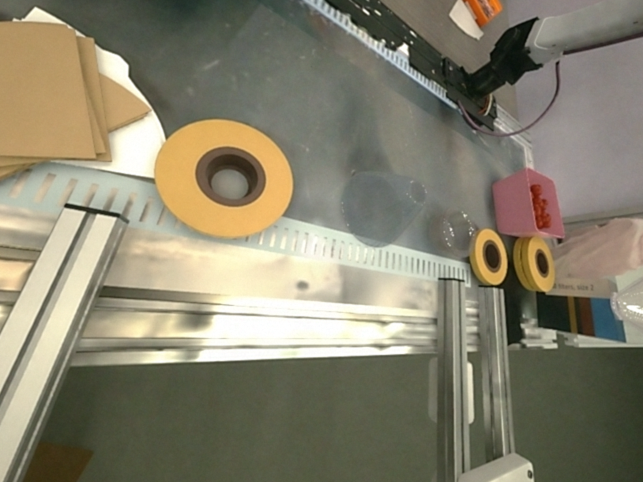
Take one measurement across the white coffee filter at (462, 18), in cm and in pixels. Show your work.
Physical size ≈ 9.9 cm
Edges: (454, 5), (475, 37)
Size in the image = sqrt((475 - 454)^2 + (37 - 5)^2) = 38 px
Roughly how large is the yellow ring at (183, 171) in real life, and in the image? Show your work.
Physical size ≈ 11.7 cm
Edges: (223, 120), (223, 238)
Size in the image = 238 - 120 = 118 px
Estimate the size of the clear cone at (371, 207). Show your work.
Physical size ≈ 9.9 cm
Edges: (341, 203), (416, 215)
Size in the image = sqrt((416 - 341)^2 + (215 - 203)^2) = 76 px
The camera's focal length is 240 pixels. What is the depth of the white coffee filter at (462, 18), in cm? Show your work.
Distance = focal length * physical size / size in the image = 240 * 9.9 / 38 = 62.5 cm
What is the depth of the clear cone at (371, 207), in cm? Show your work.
Distance = focal length * physical size / size in the image = 240 * 9.9 / 76 = 31.3 cm
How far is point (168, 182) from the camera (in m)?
0.204
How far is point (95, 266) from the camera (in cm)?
17.0
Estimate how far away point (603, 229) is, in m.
0.503
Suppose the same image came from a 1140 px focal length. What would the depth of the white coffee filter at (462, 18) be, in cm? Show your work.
Distance = focal length * physical size / size in the image = 1140 * 9.9 / 38 = 297.0 cm
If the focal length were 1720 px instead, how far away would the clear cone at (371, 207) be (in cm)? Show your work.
Distance = focal length * physical size / size in the image = 1720 * 9.9 / 76 = 224.1 cm
